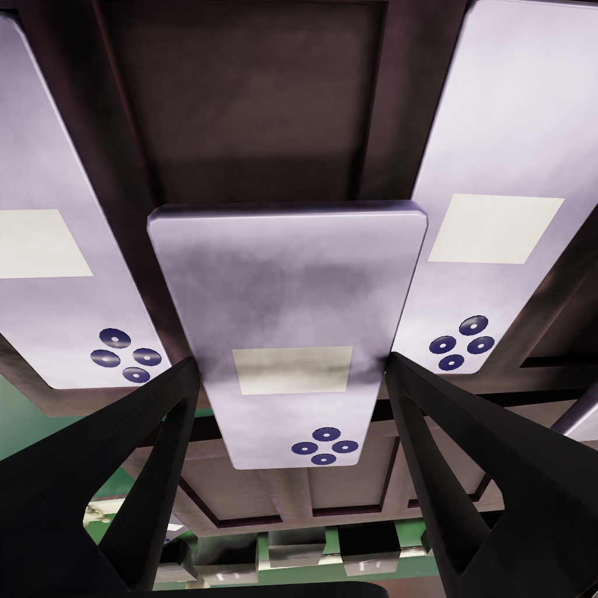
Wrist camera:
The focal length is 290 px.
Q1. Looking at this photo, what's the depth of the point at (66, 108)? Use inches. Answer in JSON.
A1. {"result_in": 3.4}

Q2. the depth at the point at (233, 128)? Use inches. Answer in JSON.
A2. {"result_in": 3.9}

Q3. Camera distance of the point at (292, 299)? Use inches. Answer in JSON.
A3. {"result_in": 3.6}

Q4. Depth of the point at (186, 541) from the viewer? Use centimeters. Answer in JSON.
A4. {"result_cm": 48.6}

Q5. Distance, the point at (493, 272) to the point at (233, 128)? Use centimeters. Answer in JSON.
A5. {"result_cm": 12.3}

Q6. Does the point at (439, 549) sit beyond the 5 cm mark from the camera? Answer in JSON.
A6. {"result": true}

